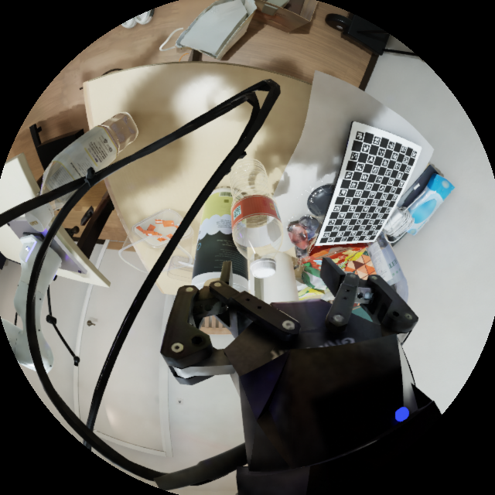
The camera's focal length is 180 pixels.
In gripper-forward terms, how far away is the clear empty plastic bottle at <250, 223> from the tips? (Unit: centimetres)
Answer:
roughly 3.5 centimetres
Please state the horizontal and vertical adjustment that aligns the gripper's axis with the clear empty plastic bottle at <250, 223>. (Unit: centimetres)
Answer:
2.3 centimetres left, then 3.2 centimetres up
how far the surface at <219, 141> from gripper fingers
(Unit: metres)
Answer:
roughly 0.216 metres
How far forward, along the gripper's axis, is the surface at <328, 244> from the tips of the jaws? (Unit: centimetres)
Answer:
roughly 23.1 centimetres
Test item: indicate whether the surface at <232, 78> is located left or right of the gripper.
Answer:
left
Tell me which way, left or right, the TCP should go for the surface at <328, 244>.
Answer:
right
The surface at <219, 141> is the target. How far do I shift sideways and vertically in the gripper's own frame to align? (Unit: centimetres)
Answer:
7.0 centimetres left, then 14.9 centimetres up
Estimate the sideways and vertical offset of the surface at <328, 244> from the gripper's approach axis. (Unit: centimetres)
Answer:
18.5 centimetres right, then 6.2 centimetres down
